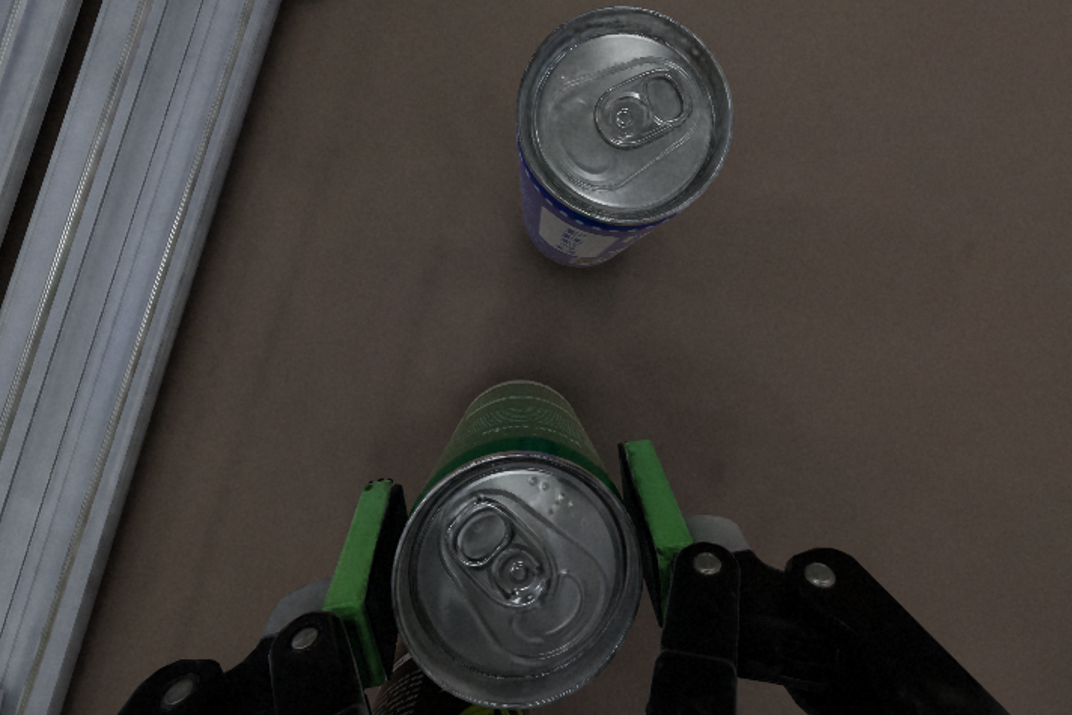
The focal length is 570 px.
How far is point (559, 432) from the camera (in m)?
0.142
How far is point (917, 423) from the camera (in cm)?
27.2
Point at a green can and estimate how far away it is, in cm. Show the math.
Position in the image: (551, 521)
Edges: (418, 494), (635, 616)
Apparent size = √((635 - 418)² + (616 - 494)²) = 249 px
True size ≈ 5.2 cm
Distance = focal length · true size / apparent size = 570 · 5.2 / 249 = 11.9 cm
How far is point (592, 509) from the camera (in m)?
0.120
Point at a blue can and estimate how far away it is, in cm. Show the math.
Position in the image: (625, 130)
Edges: (616, 6), (634, 242)
Apparent size = √((634 - 616)² + (242 - 6)²) = 237 px
True size ≈ 5.7 cm
Distance = focal length · true size / apparent size = 570 · 5.7 / 237 = 13.7 cm
